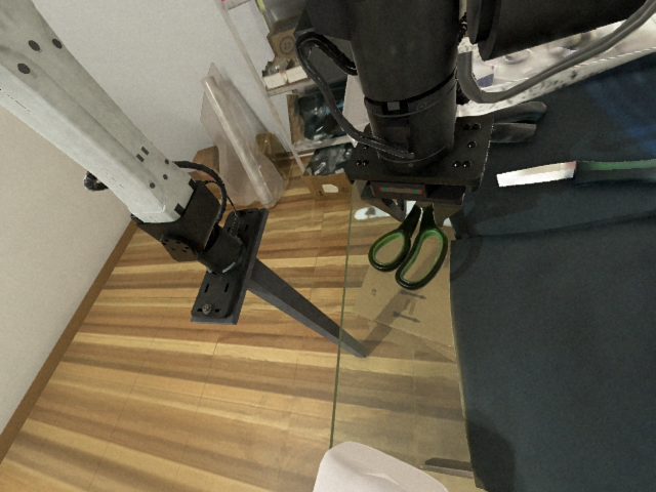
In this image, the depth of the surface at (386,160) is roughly 0.193 m.
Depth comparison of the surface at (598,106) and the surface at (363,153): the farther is the surface at (598,106).
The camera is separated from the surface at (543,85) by 0.355 m.
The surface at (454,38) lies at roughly 0.131 m from the camera.
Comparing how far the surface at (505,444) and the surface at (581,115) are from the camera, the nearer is the surface at (505,444).
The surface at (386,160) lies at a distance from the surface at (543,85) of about 0.341 m.
